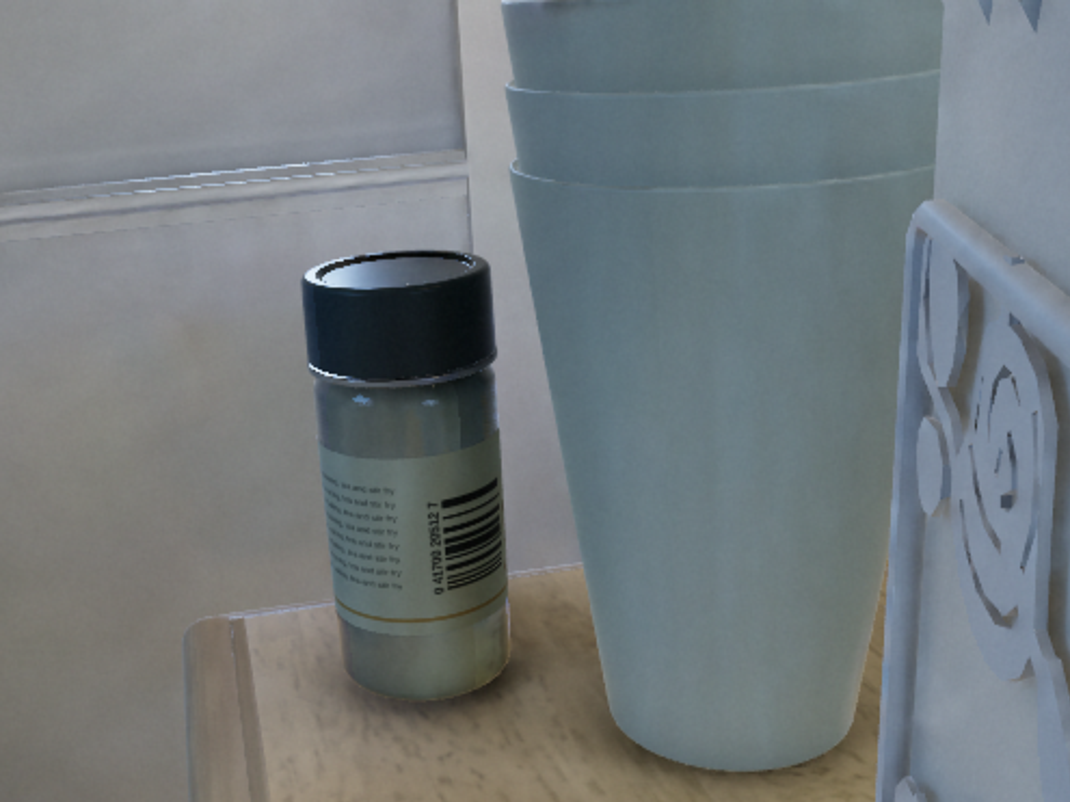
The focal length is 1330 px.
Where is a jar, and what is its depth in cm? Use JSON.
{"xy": [368, 344], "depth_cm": 29.1}
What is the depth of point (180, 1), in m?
1.251
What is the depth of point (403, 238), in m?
1.360
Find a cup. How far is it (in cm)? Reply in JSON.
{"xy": [580, 132], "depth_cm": 23.9}
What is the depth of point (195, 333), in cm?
135.4
